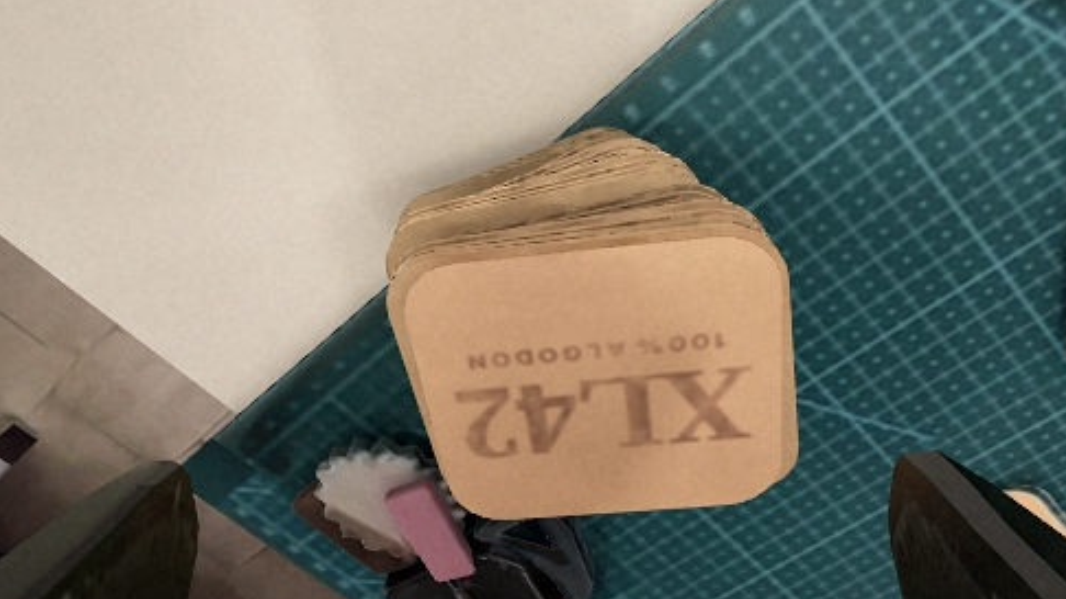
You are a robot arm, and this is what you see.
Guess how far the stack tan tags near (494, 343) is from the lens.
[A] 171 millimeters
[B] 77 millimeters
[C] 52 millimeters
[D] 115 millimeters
D
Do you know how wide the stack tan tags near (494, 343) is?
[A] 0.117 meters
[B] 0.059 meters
B
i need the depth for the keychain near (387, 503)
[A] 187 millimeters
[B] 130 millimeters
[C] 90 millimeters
A
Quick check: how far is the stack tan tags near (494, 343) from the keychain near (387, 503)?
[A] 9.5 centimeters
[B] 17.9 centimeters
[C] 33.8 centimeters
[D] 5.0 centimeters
A
